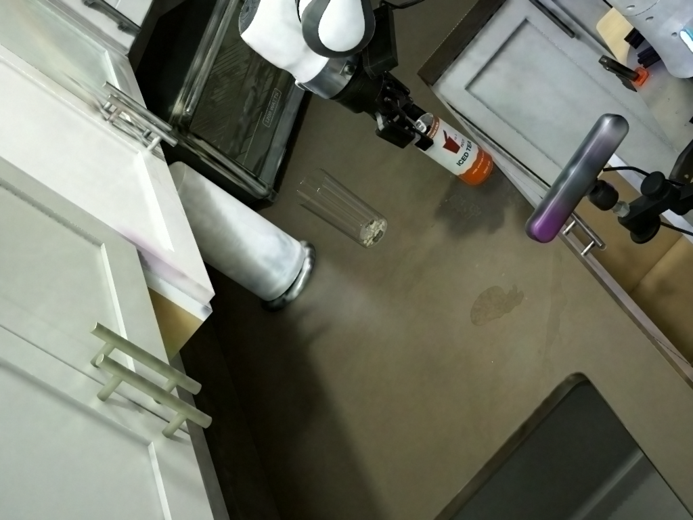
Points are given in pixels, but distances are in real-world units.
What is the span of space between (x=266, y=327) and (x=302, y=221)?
23.7 centimetres

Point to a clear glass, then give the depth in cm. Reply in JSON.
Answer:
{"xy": [356, 220], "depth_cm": 245.0}

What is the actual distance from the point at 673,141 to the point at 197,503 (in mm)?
1178

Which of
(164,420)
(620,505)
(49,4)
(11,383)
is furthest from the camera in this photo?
(49,4)

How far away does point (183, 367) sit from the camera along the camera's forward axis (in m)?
2.555

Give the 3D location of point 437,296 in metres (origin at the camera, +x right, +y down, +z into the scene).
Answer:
(0.144, 0.057, 2.260)

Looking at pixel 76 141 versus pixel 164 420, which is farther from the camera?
pixel 76 141

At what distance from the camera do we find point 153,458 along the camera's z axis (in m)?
1.295

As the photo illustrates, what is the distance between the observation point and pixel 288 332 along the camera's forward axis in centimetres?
255.8

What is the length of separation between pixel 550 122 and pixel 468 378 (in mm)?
918

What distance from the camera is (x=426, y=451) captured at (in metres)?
2.071

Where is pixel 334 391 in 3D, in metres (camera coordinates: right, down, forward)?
(-0.019, 0.215, 2.340)

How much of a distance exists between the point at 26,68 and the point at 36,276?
0.674 meters

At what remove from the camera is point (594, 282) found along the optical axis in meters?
1.984

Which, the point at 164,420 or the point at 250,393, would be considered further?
the point at 250,393

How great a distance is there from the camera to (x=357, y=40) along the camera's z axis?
194.0 cm

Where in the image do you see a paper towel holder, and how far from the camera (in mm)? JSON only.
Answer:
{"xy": [283, 300], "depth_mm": 2610}

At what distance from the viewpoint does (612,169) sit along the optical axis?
1.663 m

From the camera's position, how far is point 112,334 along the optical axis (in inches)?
53.14
